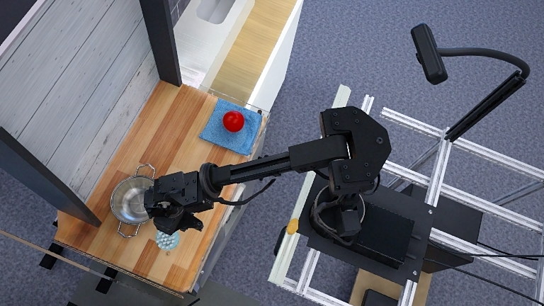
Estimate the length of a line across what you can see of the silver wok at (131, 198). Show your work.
Actual size: about 11.7 cm
Edges: (130, 237), (133, 175)
Apparent size = sqrt((133 - 130)^2 + (237 - 175)^2) = 62 px
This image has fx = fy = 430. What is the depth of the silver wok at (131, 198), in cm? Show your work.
Distance = focal length * actual size / apparent size = 430 * 11.7 / 62 = 81.1 cm
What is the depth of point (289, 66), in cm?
170.2
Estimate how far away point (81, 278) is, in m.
1.331
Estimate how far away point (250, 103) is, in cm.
107.4
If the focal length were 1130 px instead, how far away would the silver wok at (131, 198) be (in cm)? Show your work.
Distance = focal length * actual size / apparent size = 1130 * 11.7 / 62 = 213.2 cm
